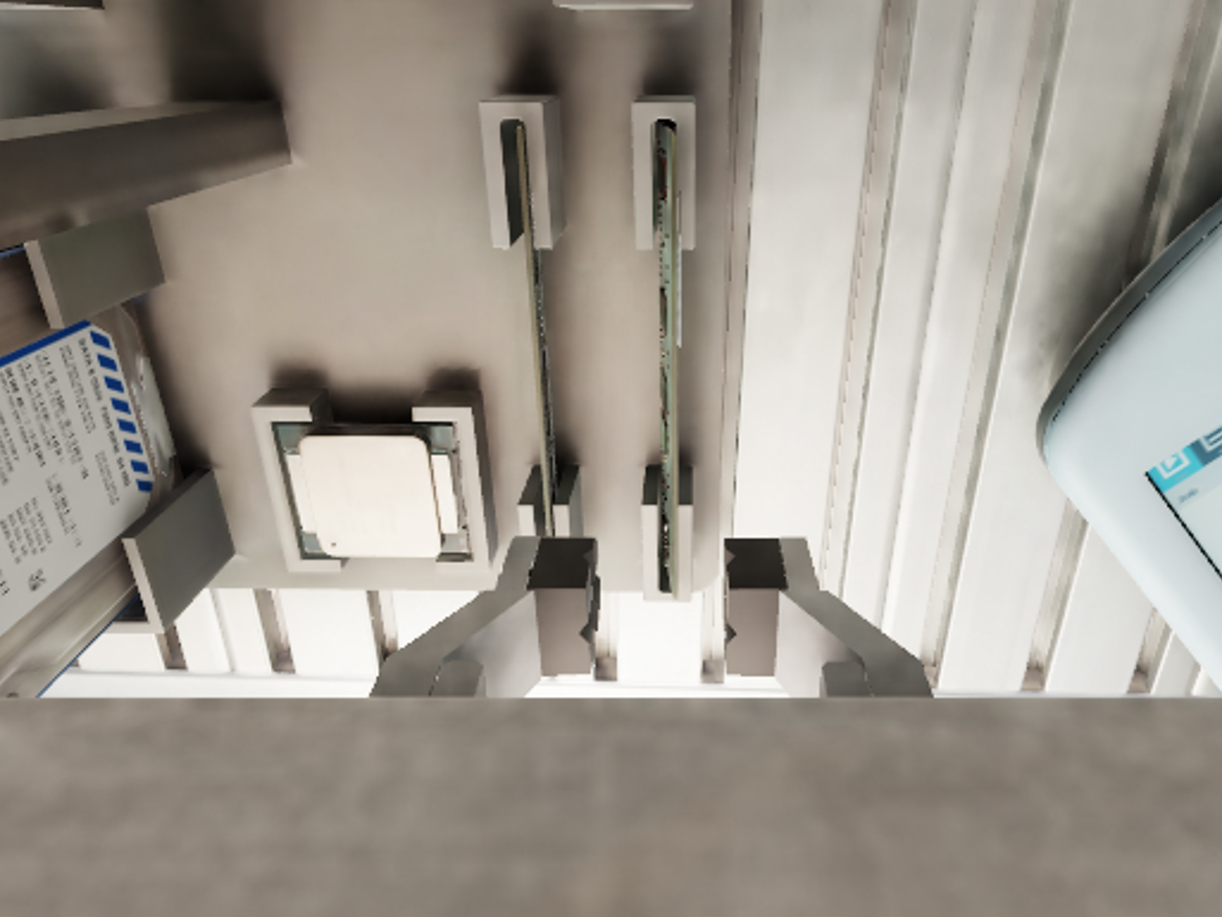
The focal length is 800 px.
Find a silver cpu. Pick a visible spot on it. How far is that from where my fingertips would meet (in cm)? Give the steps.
Where the fingertips would meet: pixel (660, 569), depth ~ 14.6 cm
Silver cpu: pixel (363, 518), depth ~ 24.4 cm
Ahead = object depth - fingertip depth = 24.4 - 14.6 = 9.8 cm
Right of the fingertips ~ -9.4 cm
Down from the fingertips ~ 0.8 cm
Distance = sqrt(ahead**2 + right**2 + down**2) = sqrt(9.8**2 + (-9.4)**2 + 0.8**2) = 13.6 cm
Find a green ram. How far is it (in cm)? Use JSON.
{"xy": [672, 265], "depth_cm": 19.6}
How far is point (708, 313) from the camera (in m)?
0.233
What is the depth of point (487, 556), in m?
0.252
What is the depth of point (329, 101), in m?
0.211
